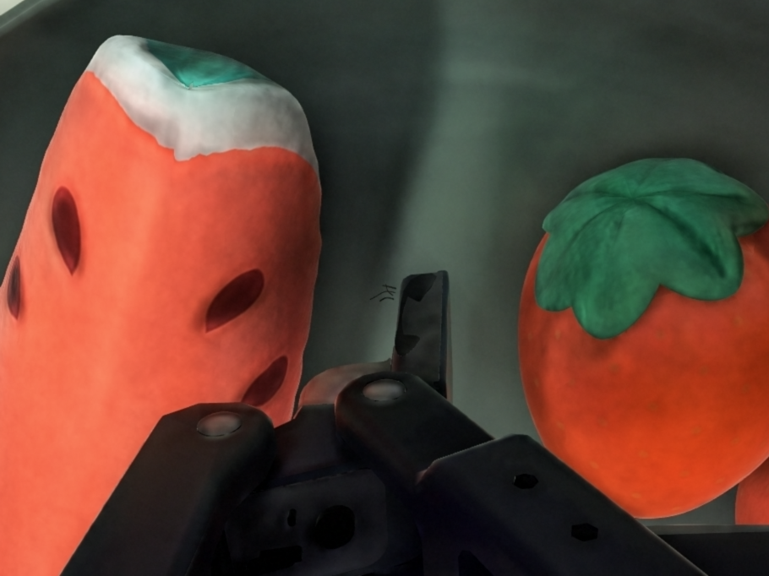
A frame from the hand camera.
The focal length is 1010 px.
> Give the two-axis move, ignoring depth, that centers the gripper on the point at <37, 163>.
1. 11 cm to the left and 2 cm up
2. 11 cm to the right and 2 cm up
1
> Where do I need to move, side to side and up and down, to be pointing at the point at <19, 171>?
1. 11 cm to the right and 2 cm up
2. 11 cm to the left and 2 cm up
2
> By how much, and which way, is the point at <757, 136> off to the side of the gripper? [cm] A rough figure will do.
2 cm to the right
